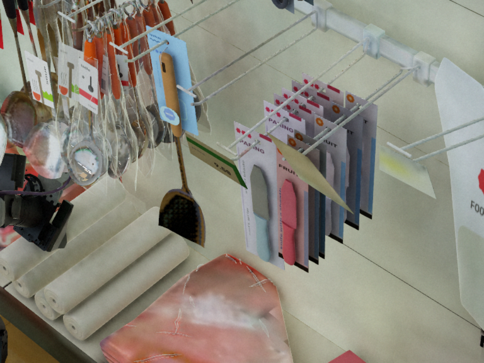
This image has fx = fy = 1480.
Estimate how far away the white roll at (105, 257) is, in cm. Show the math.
Physical size ≈ 6.0 cm
Opposite edges: (98, 248), (117, 273)
Apparent size = √((117 − 98)² + (273 − 248)²) = 31 px
Depth = focal length × physical size / apparent size = 1480 × 6.0 / 31 = 286.5 cm
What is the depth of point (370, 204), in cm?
220.4
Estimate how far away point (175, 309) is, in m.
2.760
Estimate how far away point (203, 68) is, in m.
2.591
